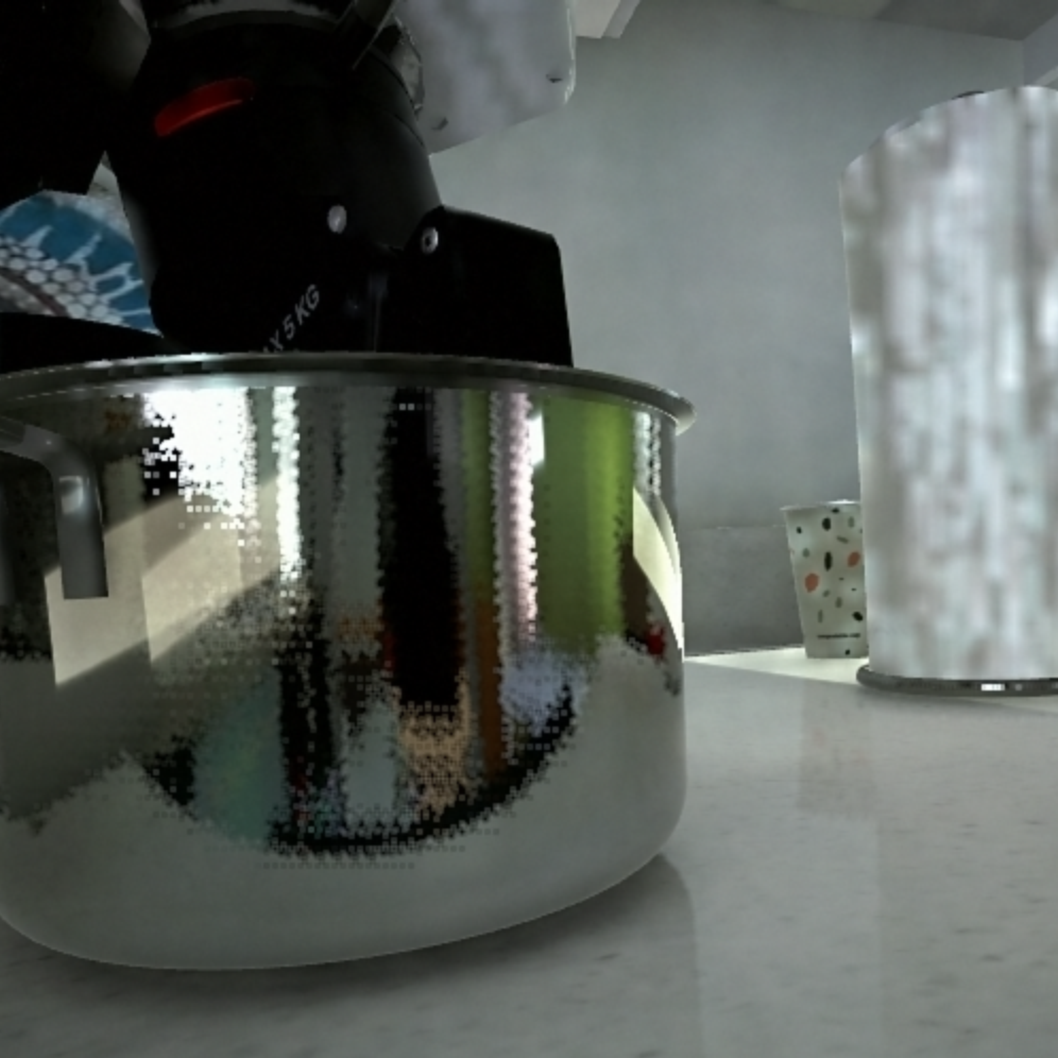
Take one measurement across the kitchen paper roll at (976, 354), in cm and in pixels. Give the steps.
Actual size ≈ 27.6 cm
Edges: (960, 98), (997, 679)
Size in pixels = √((997 - 960)² + (679 - 98)²) = 582 px
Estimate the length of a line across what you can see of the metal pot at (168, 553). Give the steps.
Actual size ≈ 10.0 cm
Edges: (247, 353), (253, 968)
Size in pixels = √((253 - 247)² + (968 - 353)²) = 615 px
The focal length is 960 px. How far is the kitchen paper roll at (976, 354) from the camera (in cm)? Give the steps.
Depth = focal length · actual size / size in pixels = 960 · 27.6 / 582 = 45.5 cm
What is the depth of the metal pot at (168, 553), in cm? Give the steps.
Depth = focal length · actual size / size in pixels = 960 · 10.0 / 615 = 15.6 cm
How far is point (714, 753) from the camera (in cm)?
35.6
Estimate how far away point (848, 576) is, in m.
0.666
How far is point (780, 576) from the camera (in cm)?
79.1
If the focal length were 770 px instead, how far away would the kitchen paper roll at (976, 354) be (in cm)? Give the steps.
Depth = focal length · actual size / size in pixels = 770 · 27.6 / 582 = 36.5 cm
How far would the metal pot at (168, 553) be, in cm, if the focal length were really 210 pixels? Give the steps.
Depth = focal length · actual size / size in pixels = 210 · 10.0 / 615 = 3.4 cm
